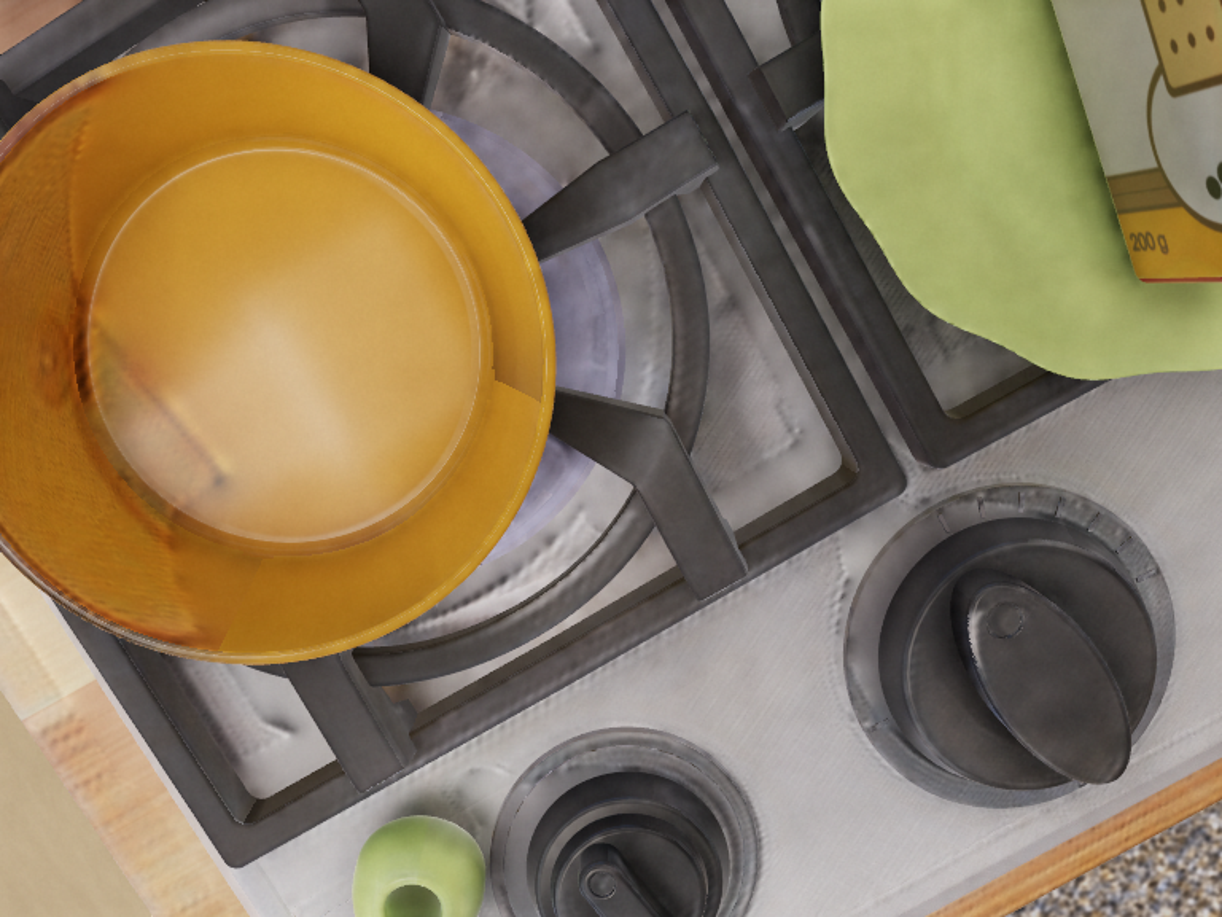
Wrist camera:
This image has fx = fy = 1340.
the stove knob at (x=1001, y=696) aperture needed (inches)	1.8
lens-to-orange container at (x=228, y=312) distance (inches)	8.1
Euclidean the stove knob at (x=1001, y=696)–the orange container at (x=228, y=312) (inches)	5.4
